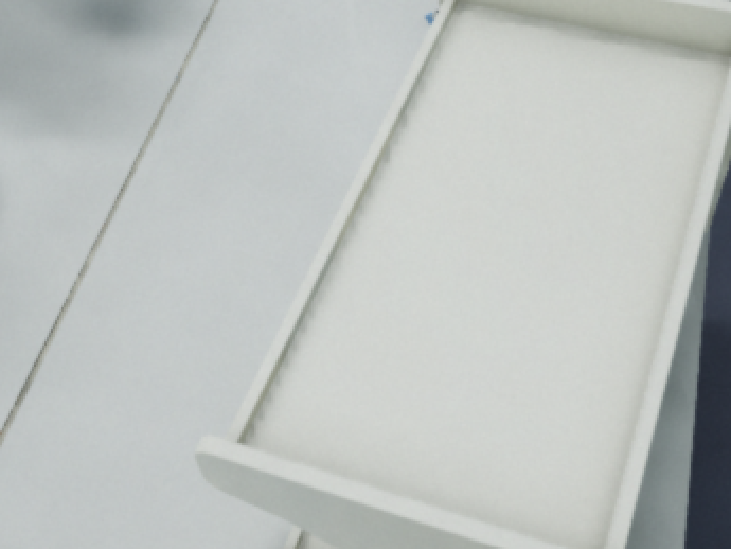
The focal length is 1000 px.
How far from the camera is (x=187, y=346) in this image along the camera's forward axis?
0.630 meters

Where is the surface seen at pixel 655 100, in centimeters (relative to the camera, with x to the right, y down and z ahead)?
(14.6, -8.8, 49.7)

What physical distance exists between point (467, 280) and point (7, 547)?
30.9 centimetres

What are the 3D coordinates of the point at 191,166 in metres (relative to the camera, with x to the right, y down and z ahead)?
(-0.121, -0.076, 0.712)

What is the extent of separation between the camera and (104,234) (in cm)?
68.6

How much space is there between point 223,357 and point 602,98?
278 millimetres

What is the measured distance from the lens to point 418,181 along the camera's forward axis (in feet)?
1.587

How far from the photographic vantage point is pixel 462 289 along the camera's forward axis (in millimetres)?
447

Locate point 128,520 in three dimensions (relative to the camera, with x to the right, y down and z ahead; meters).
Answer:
(-0.132, 0.137, 0.572)

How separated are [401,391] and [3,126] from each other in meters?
0.460

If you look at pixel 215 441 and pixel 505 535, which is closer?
pixel 505 535

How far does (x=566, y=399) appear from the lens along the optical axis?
0.412m

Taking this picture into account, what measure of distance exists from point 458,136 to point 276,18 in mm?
340

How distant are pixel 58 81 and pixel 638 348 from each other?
52.5 centimetres

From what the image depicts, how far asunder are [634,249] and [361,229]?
126 millimetres

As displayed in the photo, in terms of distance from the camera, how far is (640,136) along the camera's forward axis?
0.485 metres

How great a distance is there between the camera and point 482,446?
1.329 ft

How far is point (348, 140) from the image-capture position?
2.331 ft

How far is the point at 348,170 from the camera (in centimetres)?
69.6
